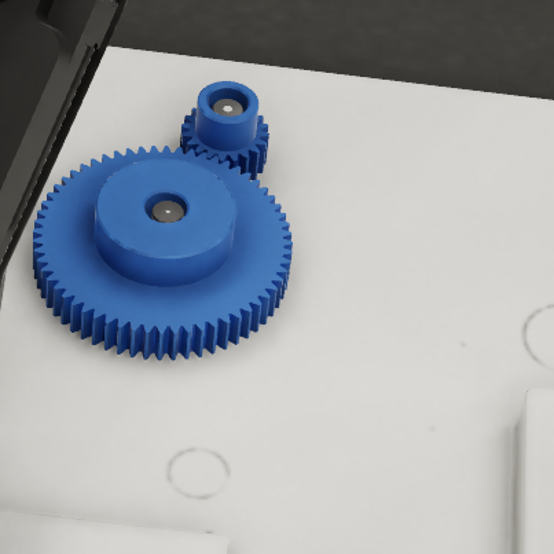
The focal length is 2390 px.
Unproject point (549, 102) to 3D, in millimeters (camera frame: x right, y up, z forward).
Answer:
(73, 47, 639)

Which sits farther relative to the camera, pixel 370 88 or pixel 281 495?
pixel 370 88

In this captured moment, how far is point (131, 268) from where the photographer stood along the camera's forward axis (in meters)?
0.567

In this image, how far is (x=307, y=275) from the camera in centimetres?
58.9

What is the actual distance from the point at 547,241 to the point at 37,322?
131 mm

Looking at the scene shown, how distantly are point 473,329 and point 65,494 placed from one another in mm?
110

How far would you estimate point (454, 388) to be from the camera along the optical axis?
56.9 centimetres

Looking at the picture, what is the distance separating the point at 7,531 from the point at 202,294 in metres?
0.081

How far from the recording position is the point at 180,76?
0.633 metres

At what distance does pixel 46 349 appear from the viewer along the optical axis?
1.859 feet

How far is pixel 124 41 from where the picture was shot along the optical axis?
649 mm

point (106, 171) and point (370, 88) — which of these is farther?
point (370, 88)

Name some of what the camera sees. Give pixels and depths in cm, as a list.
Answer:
- large blue gear [167,290]: 56.9 cm

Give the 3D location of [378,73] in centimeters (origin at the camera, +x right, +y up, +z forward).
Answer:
(2.8, 5.5, 65.0)

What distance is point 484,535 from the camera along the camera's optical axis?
0.541 meters

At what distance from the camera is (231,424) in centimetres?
55.6

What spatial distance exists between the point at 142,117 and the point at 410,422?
0.385ft

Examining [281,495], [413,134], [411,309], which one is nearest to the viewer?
[281,495]
